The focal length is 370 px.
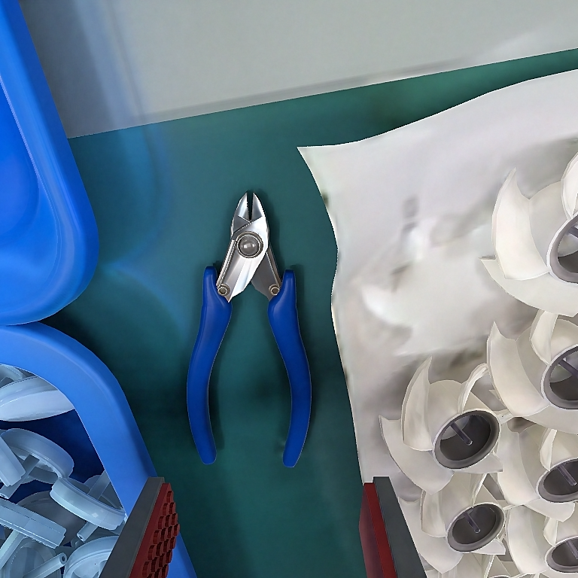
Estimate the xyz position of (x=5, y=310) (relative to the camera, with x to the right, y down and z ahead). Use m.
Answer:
(-0.084, 0.006, 0.109)

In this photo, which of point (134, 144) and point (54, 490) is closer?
point (134, 144)

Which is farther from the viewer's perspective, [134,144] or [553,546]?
[553,546]

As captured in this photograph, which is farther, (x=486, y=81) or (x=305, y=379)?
(x=305, y=379)

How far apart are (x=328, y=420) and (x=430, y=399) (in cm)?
5.9

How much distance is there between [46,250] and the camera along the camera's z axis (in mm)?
110

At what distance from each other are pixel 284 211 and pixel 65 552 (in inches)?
7.17

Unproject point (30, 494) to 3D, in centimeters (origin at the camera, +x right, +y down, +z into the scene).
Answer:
(-12.8, 10.2, 18.2)

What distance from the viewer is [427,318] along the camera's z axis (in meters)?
0.117

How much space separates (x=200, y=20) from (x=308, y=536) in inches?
9.19

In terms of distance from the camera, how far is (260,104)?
11.5 centimetres

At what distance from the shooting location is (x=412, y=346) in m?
0.119

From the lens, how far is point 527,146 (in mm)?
94

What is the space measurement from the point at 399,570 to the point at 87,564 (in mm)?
147

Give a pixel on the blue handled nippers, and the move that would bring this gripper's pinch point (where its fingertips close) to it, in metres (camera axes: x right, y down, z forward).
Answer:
(247, 238), offset (-0.008, -0.083, 0.006)

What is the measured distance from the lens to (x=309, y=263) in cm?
13.6

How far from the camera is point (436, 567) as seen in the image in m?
0.136

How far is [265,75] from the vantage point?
0.110 meters
